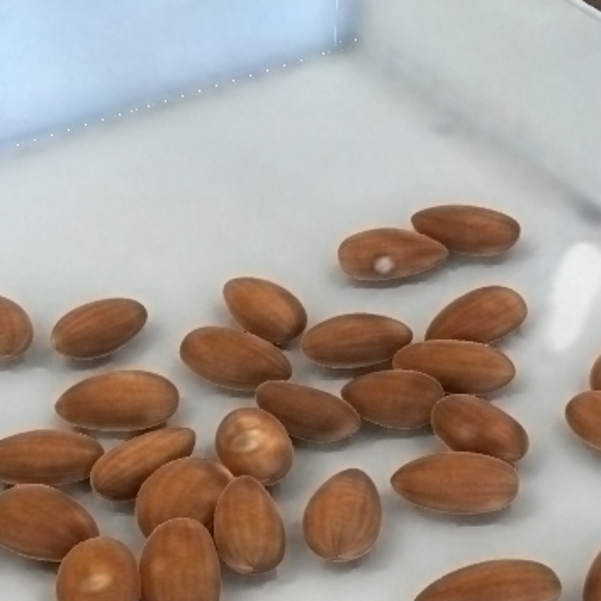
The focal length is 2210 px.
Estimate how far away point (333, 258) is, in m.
0.416
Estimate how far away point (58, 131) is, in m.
0.462
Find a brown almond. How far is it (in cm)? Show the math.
Location: (459, 589)
Opposite edges: (421, 590), (561, 590)
Apparent size = 561 - 421 = 140 px
Actual size ≈ 2.1 cm
Distance from the camera = focal length × actual size / apparent size = 2210 × 2.1 / 140 = 33.1 cm
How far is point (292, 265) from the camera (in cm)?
41.5
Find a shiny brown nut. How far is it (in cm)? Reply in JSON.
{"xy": [241, 435], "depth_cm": 35.8}
